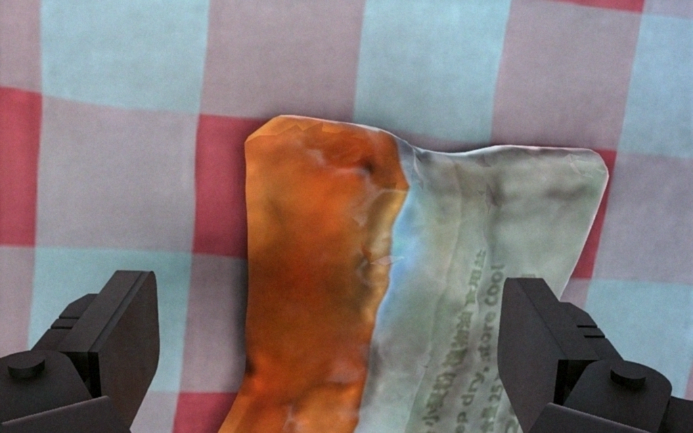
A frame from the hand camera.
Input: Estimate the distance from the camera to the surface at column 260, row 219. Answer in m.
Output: ~0.202 metres
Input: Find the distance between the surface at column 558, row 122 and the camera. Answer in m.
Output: ~0.221 metres
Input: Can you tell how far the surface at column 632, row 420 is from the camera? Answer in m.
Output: ~0.099 metres
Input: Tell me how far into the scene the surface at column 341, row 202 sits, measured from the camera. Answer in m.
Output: ~0.197 metres
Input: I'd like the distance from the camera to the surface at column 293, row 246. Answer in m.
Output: ~0.201 metres
